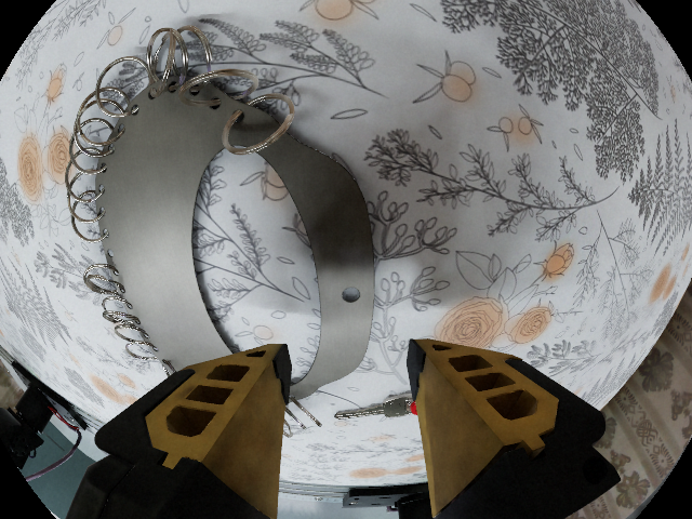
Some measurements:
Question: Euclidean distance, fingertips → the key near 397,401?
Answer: Around 6.8 centimetres, I'd say.

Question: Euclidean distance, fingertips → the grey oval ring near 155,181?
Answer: Around 9.5 centimetres, I'd say.

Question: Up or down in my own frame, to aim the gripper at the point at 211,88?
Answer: Go up.

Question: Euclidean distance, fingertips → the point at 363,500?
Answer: Around 29.6 centimetres, I'd say.

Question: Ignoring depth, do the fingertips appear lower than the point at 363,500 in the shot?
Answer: No.

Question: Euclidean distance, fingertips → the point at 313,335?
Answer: Around 2.6 centimetres, I'd say.

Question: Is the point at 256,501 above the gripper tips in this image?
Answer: No.

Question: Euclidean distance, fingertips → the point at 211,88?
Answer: Around 10.3 centimetres, I'd say.

